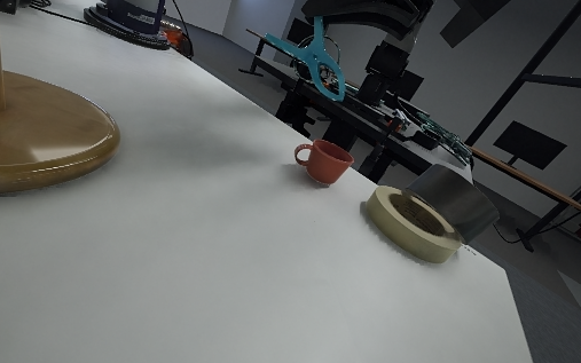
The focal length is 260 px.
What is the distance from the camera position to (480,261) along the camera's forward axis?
0.353m

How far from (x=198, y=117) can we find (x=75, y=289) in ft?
0.893

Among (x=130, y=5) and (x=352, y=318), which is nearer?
(x=352, y=318)

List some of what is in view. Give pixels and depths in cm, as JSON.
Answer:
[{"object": "beige masking tape roll", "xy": [433, 226], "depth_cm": 34.7}, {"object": "wooden stand", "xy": [45, 147], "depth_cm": 17.5}, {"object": "red cup", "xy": [320, 160], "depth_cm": 32.6}, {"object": "grey duct tape roll", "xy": [460, 195], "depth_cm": 30.9}, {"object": "blue slotted strip", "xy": [313, 57], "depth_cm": 31.3}]

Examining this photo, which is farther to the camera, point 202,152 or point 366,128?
point 366,128

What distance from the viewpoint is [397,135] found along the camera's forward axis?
57.9 centimetres

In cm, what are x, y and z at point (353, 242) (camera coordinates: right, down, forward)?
(6.3, 6.1, 26.3)

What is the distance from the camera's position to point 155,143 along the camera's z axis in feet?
0.857

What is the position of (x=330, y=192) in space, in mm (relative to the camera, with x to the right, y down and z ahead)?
(51, 15, 335)

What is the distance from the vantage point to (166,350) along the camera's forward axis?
121 millimetres

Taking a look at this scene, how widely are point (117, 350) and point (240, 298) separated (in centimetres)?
6.3

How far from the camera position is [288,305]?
17.0 cm

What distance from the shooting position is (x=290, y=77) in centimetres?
64.6

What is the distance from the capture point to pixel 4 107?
18.8 cm

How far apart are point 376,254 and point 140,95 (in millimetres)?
342

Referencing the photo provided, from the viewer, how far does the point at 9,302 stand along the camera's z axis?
4.43 inches

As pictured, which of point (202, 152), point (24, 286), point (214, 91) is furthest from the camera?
point (214, 91)

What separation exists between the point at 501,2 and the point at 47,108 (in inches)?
15.56
